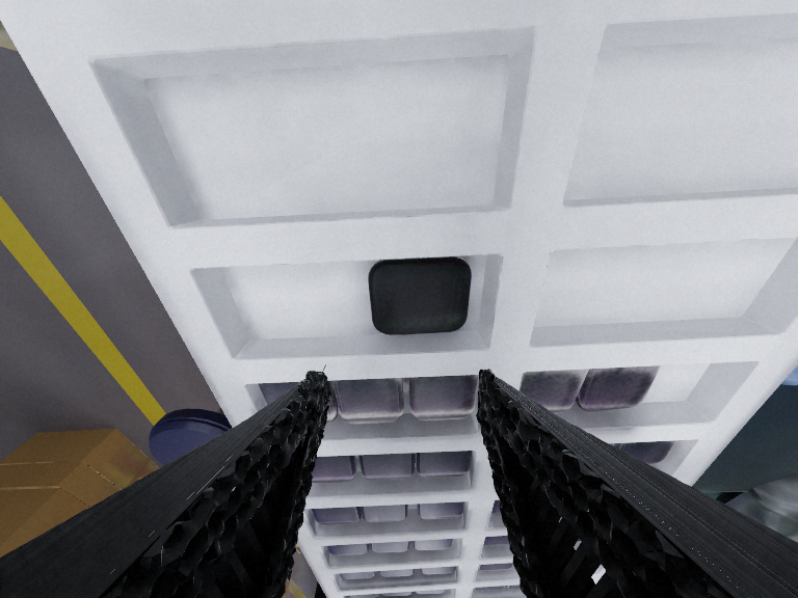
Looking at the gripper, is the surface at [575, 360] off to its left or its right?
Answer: Right.
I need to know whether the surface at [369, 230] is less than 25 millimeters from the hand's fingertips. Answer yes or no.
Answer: No.
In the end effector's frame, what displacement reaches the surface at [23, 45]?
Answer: 101 millimeters left / 103 millimeters up / 17 millimeters forward.
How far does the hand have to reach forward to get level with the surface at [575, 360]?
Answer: Approximately 25 millimeters.
